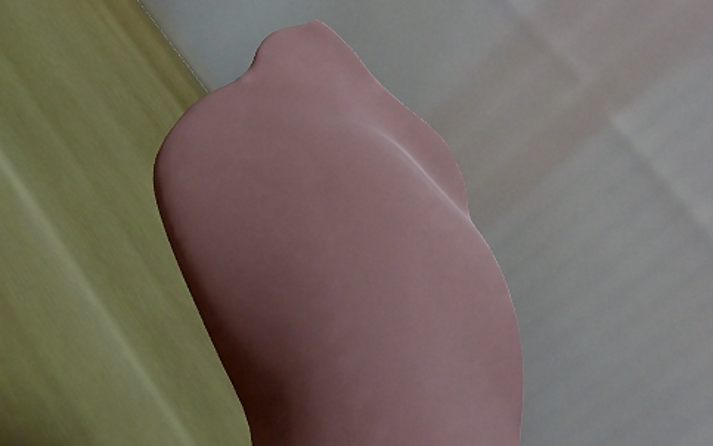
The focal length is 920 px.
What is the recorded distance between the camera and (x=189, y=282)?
12.2 cm

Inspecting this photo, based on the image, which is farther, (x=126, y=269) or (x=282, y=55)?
(x=126, y=269)

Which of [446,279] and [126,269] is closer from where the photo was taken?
[446,279]

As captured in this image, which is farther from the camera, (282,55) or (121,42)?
(121,42)

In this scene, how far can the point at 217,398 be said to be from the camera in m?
0.291

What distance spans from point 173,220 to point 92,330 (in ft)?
0.533

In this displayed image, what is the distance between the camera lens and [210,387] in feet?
0.959

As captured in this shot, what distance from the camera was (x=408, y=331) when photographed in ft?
0.374

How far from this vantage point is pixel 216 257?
12.2 centimetres

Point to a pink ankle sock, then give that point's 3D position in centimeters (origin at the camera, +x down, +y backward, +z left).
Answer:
(324, 321), at (1.2, -11.3, 0.4)

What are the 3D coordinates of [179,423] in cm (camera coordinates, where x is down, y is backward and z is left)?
(5.9, -27.4, 5.2)

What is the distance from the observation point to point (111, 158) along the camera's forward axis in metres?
0.341

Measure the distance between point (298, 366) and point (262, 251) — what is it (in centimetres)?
1.9

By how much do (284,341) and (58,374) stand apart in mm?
165

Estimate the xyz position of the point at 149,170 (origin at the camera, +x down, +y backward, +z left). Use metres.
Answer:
(-0.020, -0.351, 0.078)

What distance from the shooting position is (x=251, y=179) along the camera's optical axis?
131mm

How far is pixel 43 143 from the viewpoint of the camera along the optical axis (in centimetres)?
32.2

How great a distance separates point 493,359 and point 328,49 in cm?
8.0
